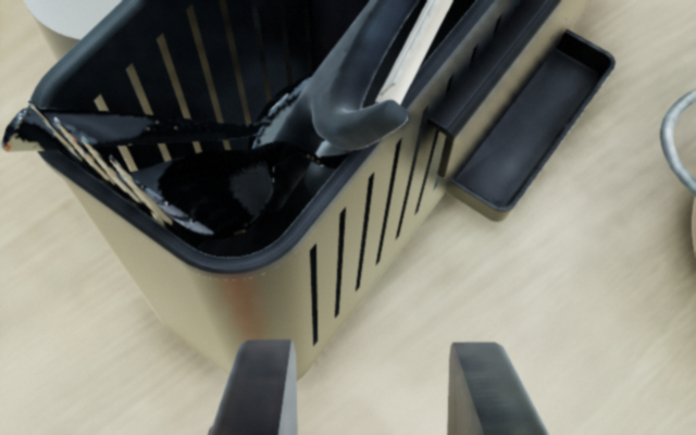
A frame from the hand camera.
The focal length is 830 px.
Q: Give me the direct distance from the black utensil at column 196, row 200 to the silver metal pot at column 690, row 182.
A: Best guess: 14.1 cm.
Q: In this photo, does the black utensil at column 196, row 200 lie less than 31 cm from the point the shot was taken from? (yes/no)
A: yes
Q: Let me know the depth of the point at column 522, row 230.
A: I'd estimate 27.3 cm.
Q: i need the depth for the point at column 458, row 216
A: 27.4 cm from the camera.
Q: Estimate depth: the silver metal pot at column 690, row 182.
A: Its depth is about 23.1 cm.
Q: Give me the direct distance from the point at column 126, row 77 to the point at column 522, row 230.
A: Just about 14.4 cm.
Q: Give me the depth of the point at column 126, row 77.
A: It's 18.1 cm away.
Q: At what distance from the camera does the point at column 529, row 250 appear?
A: Roughly 27.0 cm from the viewpoint.
